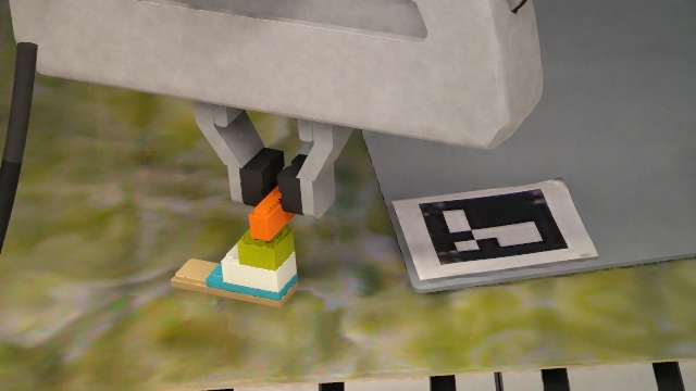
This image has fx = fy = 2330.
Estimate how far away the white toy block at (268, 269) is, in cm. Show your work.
Physical span ≈ 2.9 cm
Edges: (220, 262), (295, 274)
Span in the image = √((295 − 220)² + (274 − 262)²) = 76 px
Distance = focal length × physical span / span in the image = 2330 × 2.9 / 76 = 88.9 cm
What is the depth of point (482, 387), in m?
0.832
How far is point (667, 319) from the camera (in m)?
0.860
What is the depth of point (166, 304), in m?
0.894
